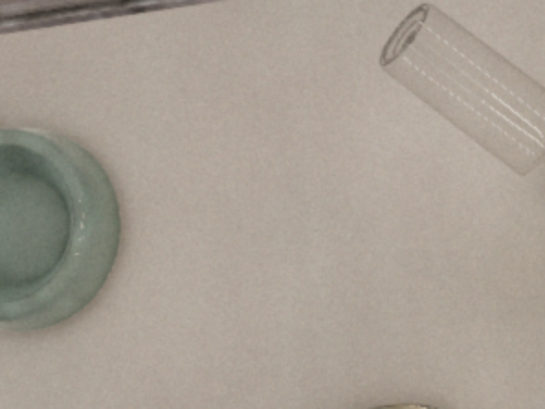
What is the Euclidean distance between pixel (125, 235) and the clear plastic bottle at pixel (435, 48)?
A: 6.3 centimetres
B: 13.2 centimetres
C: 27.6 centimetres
C: 27.6 centimetres
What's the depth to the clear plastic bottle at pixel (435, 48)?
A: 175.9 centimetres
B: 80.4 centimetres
B: 80.4 centimetres
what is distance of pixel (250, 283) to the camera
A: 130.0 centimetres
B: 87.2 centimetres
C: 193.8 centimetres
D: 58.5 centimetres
B: 87.2 centimetres
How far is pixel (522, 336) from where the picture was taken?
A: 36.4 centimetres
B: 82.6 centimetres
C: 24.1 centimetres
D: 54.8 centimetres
B: 82.6 centimetres
